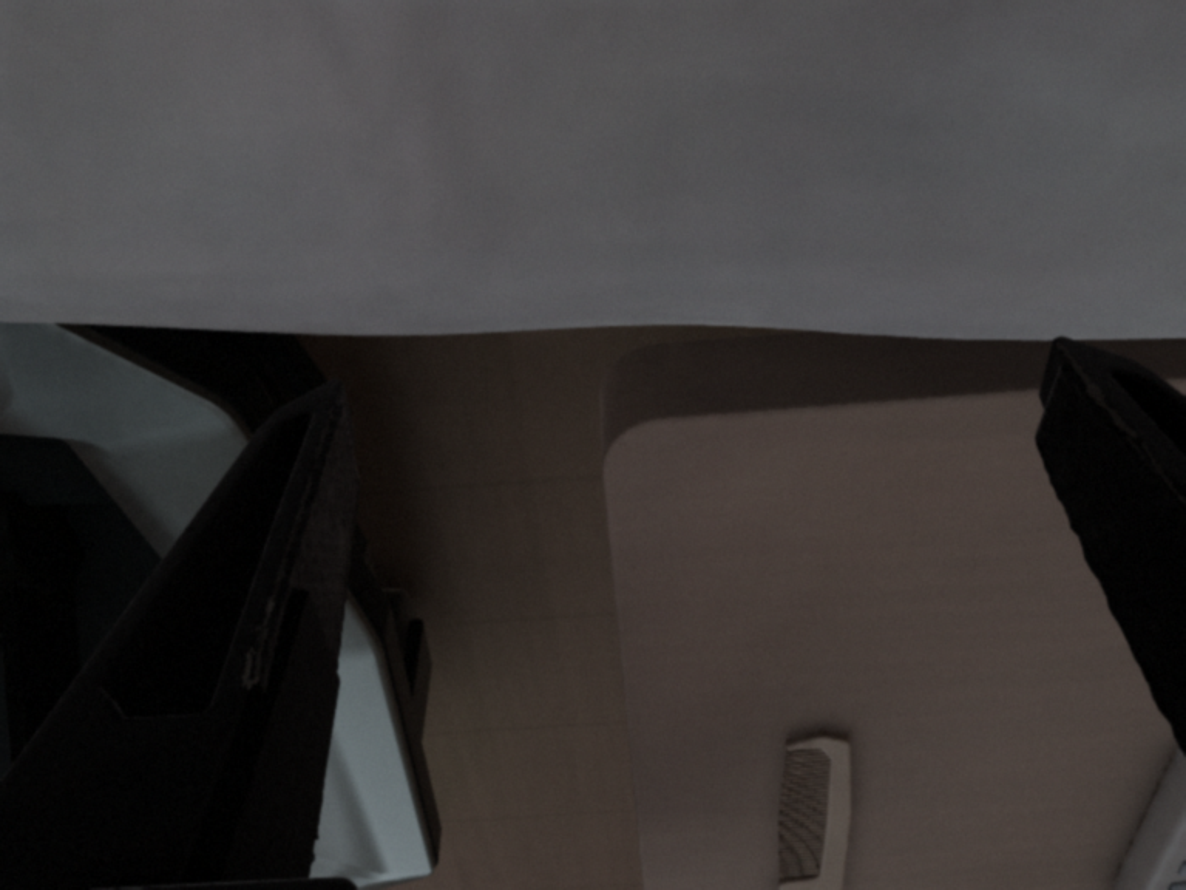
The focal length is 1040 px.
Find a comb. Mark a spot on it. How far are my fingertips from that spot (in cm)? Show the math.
Where the fingertips would meet: at (694, 383), depth ≈ 12.3 cm
Comb: at (822, 798), depth ≈ 38.6 cm
Ahead = object depth - fingertip depth = 38.6 - 12.3 = 26.3 cm
Right of the fingertips ≈ 7.3 cm
Down from the fingertips ≈ 13.8 cm
Total distance = √(ahead² + right² + down²) = √(26.3² + 7.3² + 13.8²) = 30.6 cm
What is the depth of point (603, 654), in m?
1.11
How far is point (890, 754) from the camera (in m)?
0.37
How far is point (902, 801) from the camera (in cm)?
39.4
